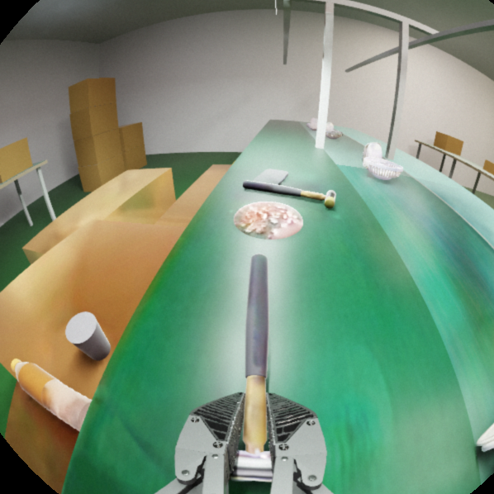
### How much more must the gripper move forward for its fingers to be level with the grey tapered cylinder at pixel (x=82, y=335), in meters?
approx. 0.127 m

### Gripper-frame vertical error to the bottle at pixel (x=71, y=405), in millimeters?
115 mm down

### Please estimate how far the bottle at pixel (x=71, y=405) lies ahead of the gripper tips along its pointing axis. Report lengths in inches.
approx. 1.9 in

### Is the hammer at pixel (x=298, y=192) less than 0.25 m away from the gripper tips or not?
no

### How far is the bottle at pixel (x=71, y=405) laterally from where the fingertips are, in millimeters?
271 mm left

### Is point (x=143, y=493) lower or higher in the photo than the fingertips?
lower

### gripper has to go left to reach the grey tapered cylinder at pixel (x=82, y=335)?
yes

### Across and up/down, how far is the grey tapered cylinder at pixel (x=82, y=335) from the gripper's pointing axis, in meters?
0.295 m left and 0.024 m down

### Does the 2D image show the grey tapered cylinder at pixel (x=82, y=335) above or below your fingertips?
above

